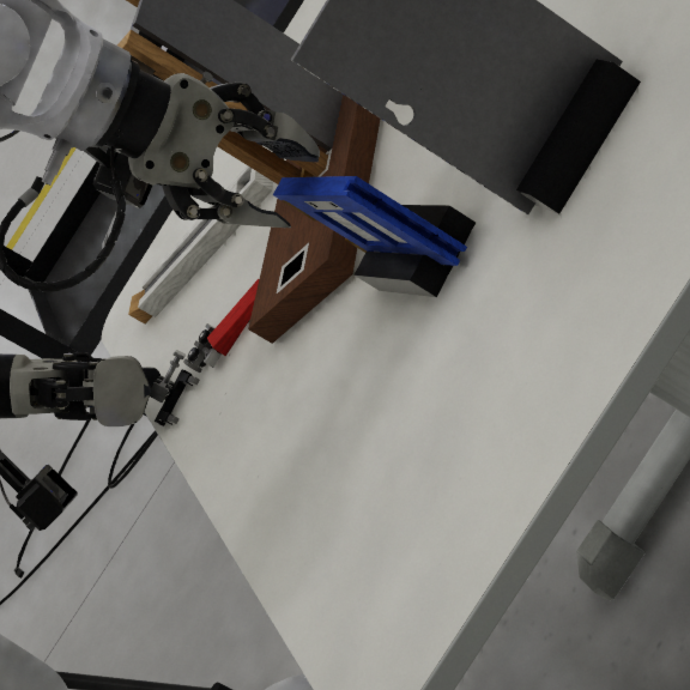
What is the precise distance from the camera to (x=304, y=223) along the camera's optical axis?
5.180 feet

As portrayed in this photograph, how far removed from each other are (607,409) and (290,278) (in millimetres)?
496

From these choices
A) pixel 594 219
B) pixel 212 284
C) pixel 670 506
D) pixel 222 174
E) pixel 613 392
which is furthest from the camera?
pixel 670 506

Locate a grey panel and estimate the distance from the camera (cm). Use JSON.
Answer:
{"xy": [382, 30], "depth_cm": 122.8}

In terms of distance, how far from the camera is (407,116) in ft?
5.19

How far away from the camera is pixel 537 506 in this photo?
1.10m

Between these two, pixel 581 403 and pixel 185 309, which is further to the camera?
pixel 185 309

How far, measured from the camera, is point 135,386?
1.68 meters

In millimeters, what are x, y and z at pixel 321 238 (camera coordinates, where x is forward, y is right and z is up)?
(1529, -18, 83)

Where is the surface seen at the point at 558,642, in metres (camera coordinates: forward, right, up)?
(2.172, 0.237, -0.330)

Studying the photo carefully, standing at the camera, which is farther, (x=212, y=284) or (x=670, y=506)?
(x=670, y=506)

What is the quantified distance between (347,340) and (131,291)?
23.17 inches

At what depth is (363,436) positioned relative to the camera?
1.34m

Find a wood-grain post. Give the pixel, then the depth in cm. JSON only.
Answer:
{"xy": [188, 246], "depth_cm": 183.5}

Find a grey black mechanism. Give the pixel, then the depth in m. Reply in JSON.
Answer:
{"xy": [194, 359], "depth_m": 1.686}

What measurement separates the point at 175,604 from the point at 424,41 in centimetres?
204.7

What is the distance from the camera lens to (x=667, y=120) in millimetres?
1203

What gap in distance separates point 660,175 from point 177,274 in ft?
2.48

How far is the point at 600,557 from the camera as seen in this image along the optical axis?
2.11m

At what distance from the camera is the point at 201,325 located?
1.75 m

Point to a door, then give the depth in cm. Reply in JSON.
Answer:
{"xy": [353, 210], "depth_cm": 133.7}
